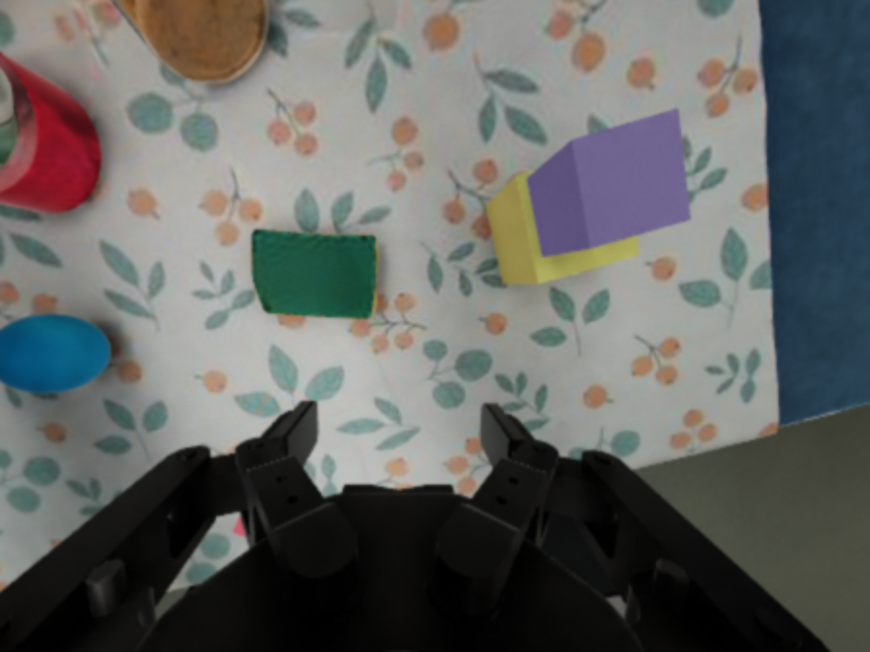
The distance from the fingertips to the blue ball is 11 inches.
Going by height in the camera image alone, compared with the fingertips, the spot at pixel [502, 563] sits lower.
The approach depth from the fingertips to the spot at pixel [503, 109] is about 5 inches.
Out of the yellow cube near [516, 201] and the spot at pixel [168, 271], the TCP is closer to the yellow cube near [516, 201].
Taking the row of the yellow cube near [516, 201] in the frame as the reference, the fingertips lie below it.
